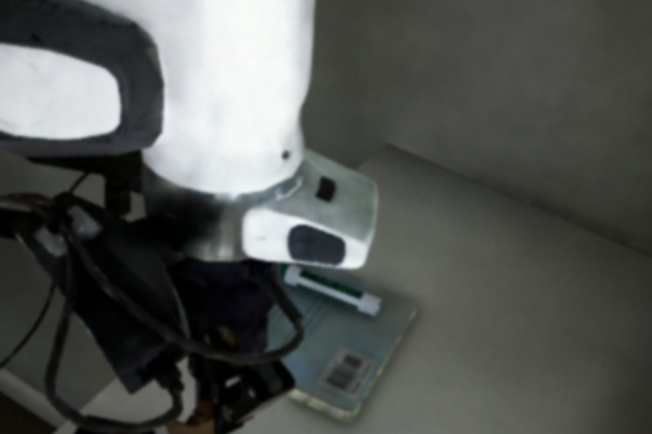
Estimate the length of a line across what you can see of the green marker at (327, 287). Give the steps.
Actual size ≈ 9.5 cm
Edges: (286, 272), (379, 308)
Size in the image = √((379 - 286)² + (308 - 272)²) = 100 px
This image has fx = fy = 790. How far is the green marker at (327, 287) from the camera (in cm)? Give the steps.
Distance = focal length · actual size / size in the image = 790 · 9.5 / 100 = 75.0 cm
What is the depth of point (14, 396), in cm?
190.6
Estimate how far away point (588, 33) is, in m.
0.809
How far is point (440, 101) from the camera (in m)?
0.935
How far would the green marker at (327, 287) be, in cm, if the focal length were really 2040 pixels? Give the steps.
Distance = focal length · actual size / size in the image = 2040 · 9.5 / 100 = 193.8 cm
